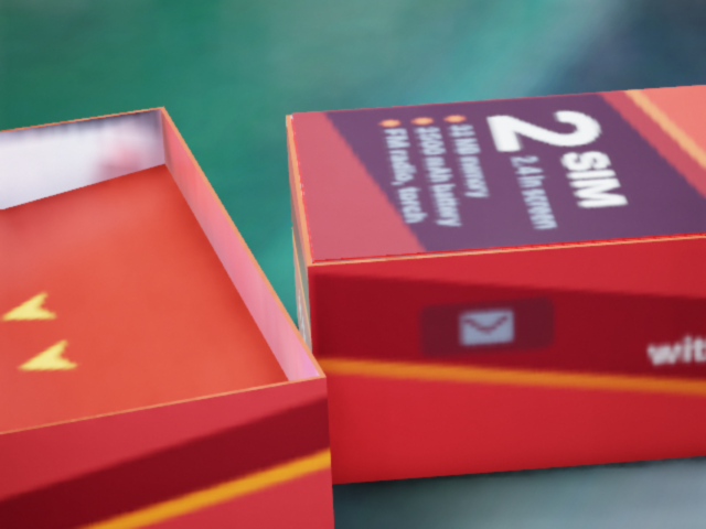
How far does the spot at pixel (448, 130) lie from the point of view of this shot (metres)? 0.570m
What is the distance between the camera and the spot at pixel (72, 84) (metres)? 0.750m
If you stretched a string from the spot at pixel (285, 427) straight to the spot at pixel (571, 248), how long would it be (metres)? 0.080m
How much is the distance from the spot at pixel (72, 84) to the spot at pixel (41, 453) (metres)? 0.305m
